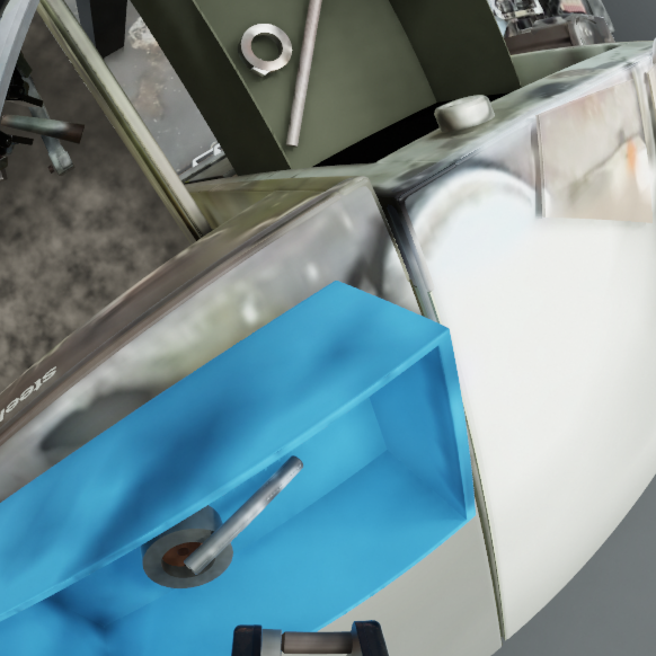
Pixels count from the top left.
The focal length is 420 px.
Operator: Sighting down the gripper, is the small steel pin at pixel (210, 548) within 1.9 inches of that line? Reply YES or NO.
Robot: YES
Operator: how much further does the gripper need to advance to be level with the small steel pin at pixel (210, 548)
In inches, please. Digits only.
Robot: 1.4
